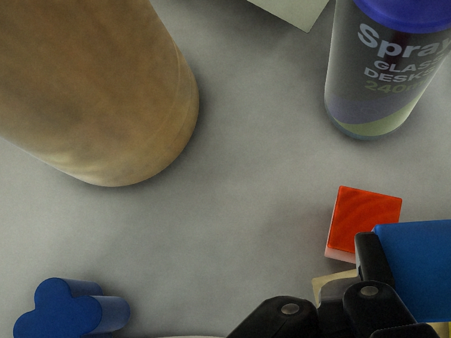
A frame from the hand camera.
### Could you work out how far sideways the hand must move to line up with the blue block at pixel (82,328), in centimetres? Reply in plain English.
For the blue block at pixel (82,328): 14.3 centimeters to the left.

### Advance the TCP 5 centimeters along its approach direction: would it remain short of the blue block at pixel (82,328)? Return a boolean.
true

### Up or down, and how much, to bring the fingers in line with the blue block at pixel (82,328) in the wrist camera picture, in centimetres? Reply in plain English.
Just 6.8 centimeters down.

